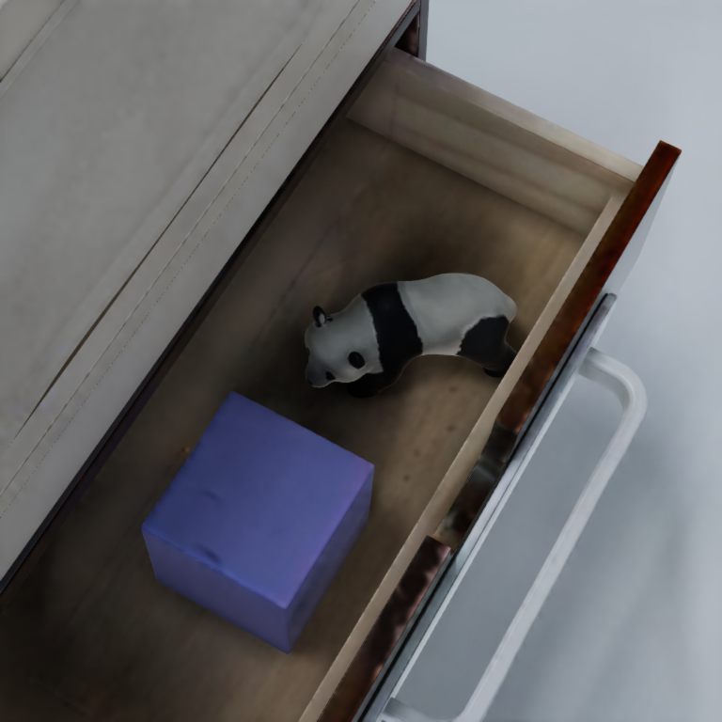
Distance from camera: which is greater, the point at (113, 563) or the point at (364, 151)?
The point at (364, 151)
Determine whether the purple block seen at (274, 557) is positioned at a distance of less than 30cm from the camera. Answer yes or no.
No
Could you estimate how far the point at (282, 274) is from the camera (centimeters)? Roughly is fine.
61cm
Checking: how far is the point at (166, 218) from the purple block seen at (274, 557) (centimeters)? Roughly is fine.
12cm
Could you work out the distance between the point at (113, 222) and the point at (248, 467) (centimeters)? Roughly is fine.
12cm
depth check: the point at (113, 222) vs the point at (211, 268), which is farther
The point at (211, 268)
